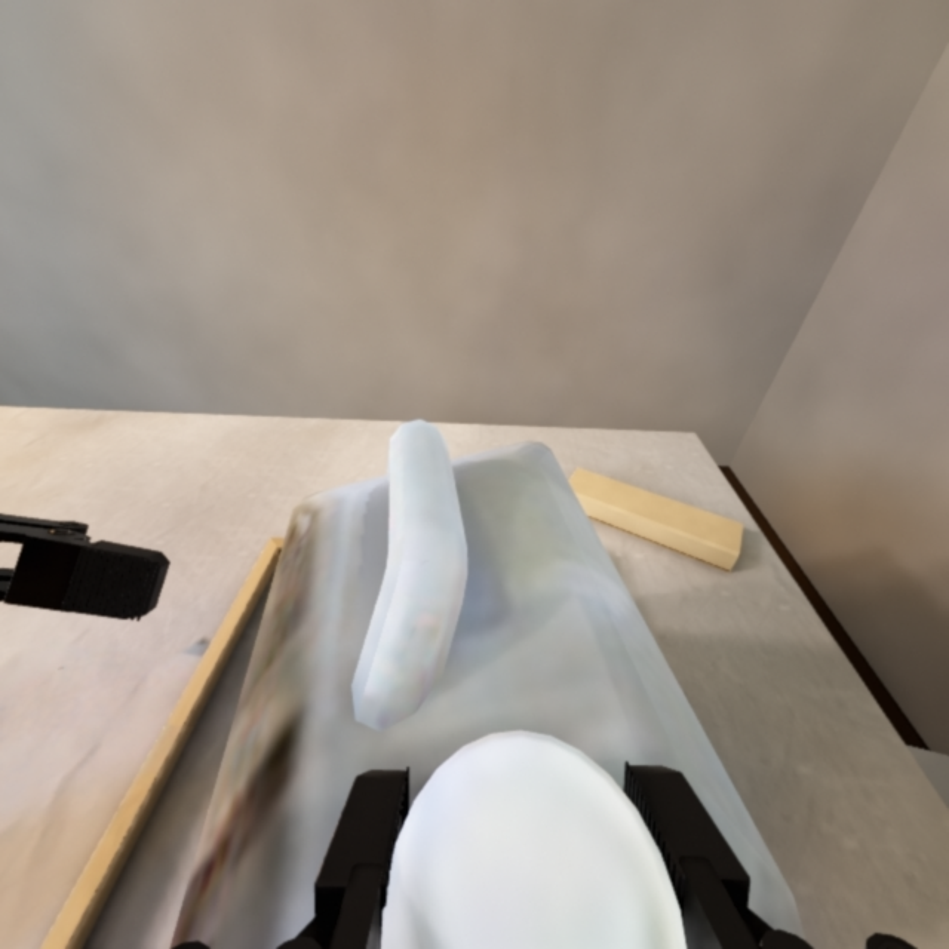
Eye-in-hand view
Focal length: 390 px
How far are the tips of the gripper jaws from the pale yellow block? 37.2 cm
